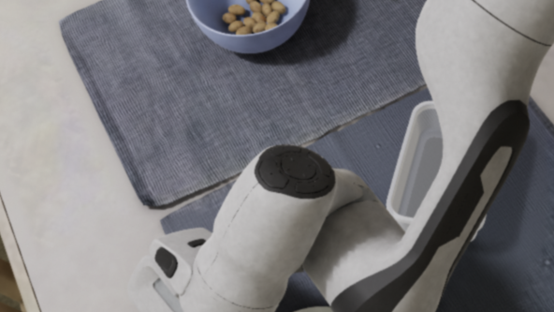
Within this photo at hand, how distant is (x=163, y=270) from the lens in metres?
1.011

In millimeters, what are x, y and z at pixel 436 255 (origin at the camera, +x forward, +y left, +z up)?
(915, -136, -85)

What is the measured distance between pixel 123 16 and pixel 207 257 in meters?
0.505

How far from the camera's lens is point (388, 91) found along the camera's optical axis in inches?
49.22

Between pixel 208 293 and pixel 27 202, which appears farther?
pixel 27 202

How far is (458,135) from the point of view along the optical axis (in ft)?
2.910

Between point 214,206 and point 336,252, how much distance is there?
0.276 meters

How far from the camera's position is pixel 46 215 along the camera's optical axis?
122.3 centimetres

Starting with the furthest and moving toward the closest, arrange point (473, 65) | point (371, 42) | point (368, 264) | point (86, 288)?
point (371, 42), point (86, 288), point (368, 264), point (473, 65)

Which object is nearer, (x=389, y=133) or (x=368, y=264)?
(x=368, y=264)

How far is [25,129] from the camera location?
129.4 cm

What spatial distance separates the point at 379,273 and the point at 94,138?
0.481 metres

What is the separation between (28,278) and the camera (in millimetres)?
1182

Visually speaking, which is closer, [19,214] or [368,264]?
[368,264]

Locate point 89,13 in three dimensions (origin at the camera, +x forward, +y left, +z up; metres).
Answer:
(1.379, 0.241, 0.183)

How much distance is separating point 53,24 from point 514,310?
0.687m

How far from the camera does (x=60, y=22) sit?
4.507 ft

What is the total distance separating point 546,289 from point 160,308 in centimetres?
39.1

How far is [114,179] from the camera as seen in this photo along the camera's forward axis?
123.8 cm

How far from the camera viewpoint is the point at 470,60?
0.876 m

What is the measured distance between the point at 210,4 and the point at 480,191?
0.541 metres

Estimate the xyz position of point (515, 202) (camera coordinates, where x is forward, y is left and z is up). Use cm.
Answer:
(114.8, -25.6, -5.0)

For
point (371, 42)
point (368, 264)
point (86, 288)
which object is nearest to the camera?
point (368, 264)
